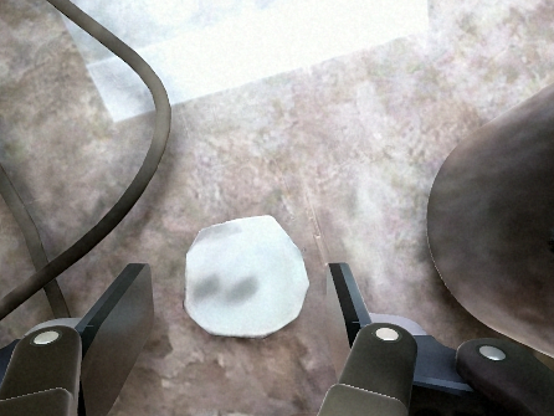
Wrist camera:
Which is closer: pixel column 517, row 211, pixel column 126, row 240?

Pixel column 517, row 211.

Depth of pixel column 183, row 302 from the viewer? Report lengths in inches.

Roughly 5.8 inches.

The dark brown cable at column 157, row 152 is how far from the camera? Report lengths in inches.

Roughly 5.5 inches.

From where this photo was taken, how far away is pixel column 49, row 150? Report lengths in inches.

Roughly 6.1 inches.

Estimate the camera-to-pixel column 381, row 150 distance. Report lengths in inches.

Roughly 6.0 inches.

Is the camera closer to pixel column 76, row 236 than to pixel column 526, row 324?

Nope.

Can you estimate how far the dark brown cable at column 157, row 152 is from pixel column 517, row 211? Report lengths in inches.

Roughly 4.1 inches.

